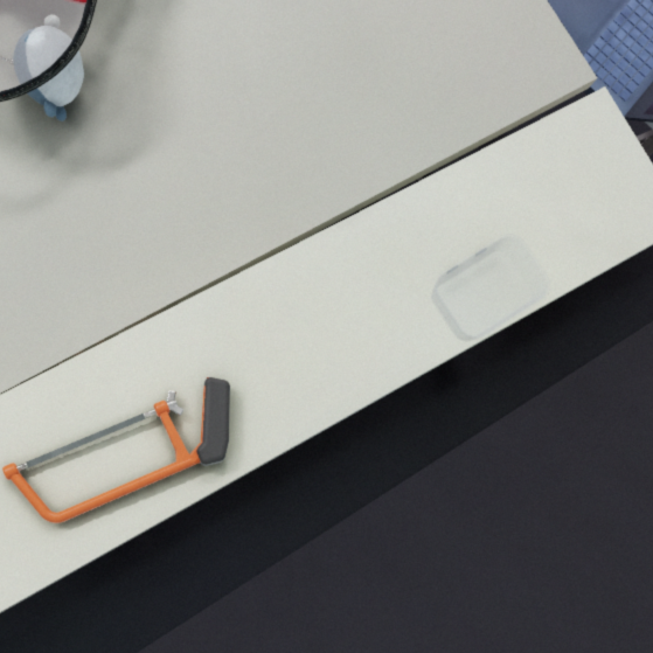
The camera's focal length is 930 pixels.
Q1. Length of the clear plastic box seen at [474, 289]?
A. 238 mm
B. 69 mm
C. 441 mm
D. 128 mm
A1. D.

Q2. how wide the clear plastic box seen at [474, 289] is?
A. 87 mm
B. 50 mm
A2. A.

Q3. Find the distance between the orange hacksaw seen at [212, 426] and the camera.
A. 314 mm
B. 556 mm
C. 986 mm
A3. C.

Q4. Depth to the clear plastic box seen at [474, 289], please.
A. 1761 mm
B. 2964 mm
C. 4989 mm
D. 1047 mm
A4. D.

